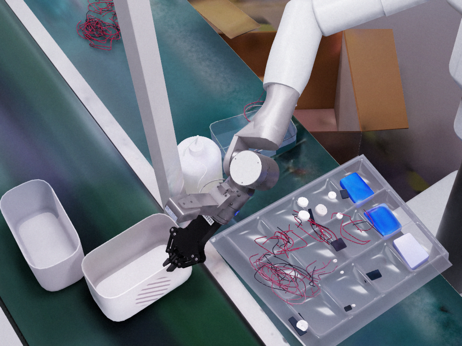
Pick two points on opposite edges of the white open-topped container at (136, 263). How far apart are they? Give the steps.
Actual span ≈ 15.4 cm
Opposite edges: (118, 234), (158, 299)
Span in the image = sqrt((158 - 118)^2 + (299 - 234)^2) = 76 px
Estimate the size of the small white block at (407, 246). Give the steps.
Actual span ≈ 7.4 cm
Opposite edges: (399, 236), (421, 264)
Span in the image = sqrt((421 - 399)^2 + (264 - 236)^2) = 36 px
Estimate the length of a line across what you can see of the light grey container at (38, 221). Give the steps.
Actual span ≈ 23.5 cm
Opposite edges: (19, 184), (70, 284)
Span in the image = sqrt((70 - 19)^2 + (284 - 184)^2) = 112 px
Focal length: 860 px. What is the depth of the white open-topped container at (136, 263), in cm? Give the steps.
Distance from the camera = focal length * actual span / span in the image = 860 * 15.4 / 76 = 174.3 cm
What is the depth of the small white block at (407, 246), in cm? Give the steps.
Distance from the camera = focal length * actual span / span in the image = 860 * 7.4 / 36 = 176.8 cm
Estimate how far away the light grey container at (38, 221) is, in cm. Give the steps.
Distance from the camera = focal length * actual span / span in the image = 860 * 23.5 / 112 = 180.4 cm
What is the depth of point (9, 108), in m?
2.050
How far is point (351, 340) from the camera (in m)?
1.699
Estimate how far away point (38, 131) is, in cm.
201.0
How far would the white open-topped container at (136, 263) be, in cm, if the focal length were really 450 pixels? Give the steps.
Distance from the camera = focal length * actual span / span in the image = 450 * 15.4 / 76 = 91.2 cm
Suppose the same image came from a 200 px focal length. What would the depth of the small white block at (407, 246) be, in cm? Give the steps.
Distance from the camera = focal length * actual span / span in the image = 200 * 7.4 / 36 = 41.1 cm
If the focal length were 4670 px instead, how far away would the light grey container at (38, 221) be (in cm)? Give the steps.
Distance from the camera = focal length * actual span / span in the image = 4670 * 23.5 / 112 = 979.9 cm
